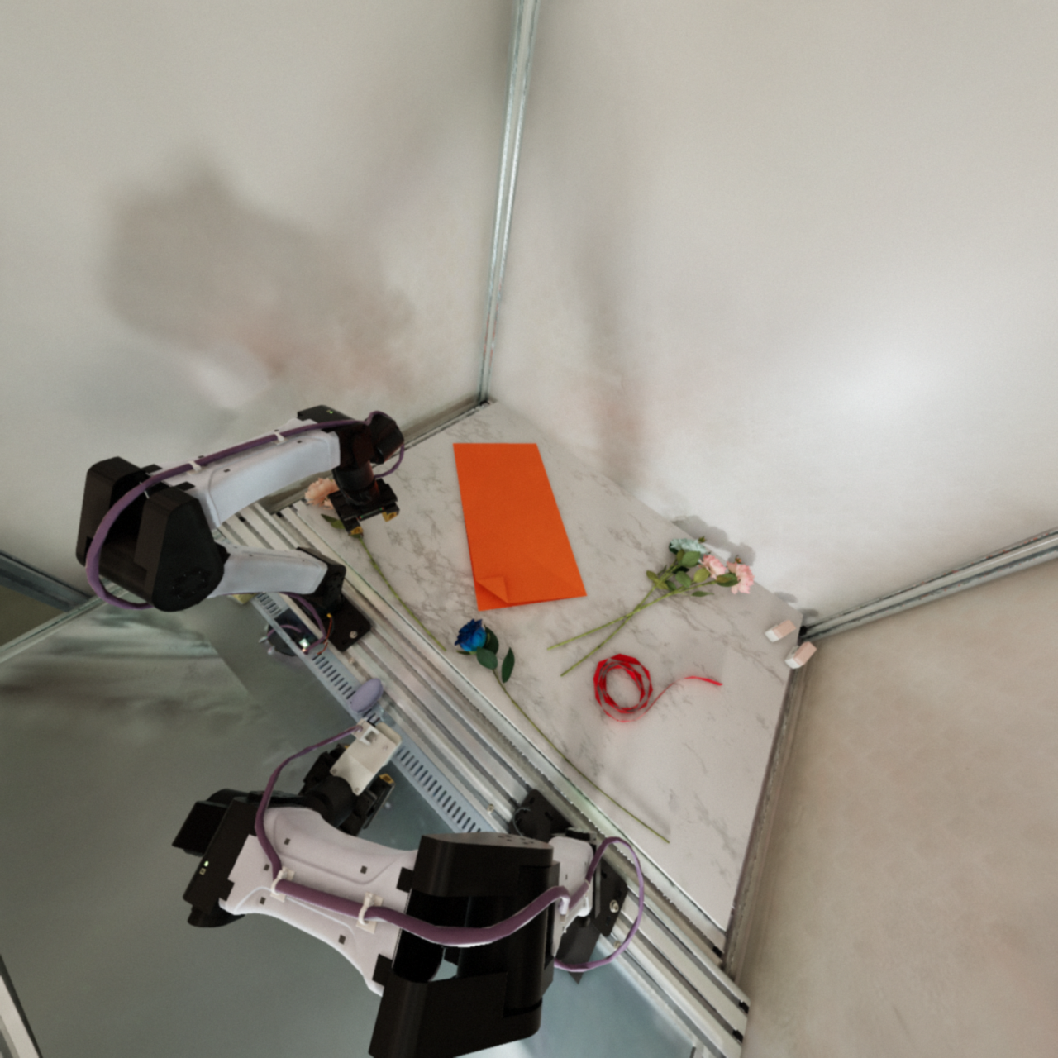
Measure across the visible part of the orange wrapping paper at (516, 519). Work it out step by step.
Real size ≈ 26.1 cm
Endpoints: (465, 527), (559, 513)
Apparent size = √((559 - 465)² + (527 - 513)²) = 95 px
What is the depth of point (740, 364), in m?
0.696
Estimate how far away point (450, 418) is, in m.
1.138
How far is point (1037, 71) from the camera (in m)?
0.377
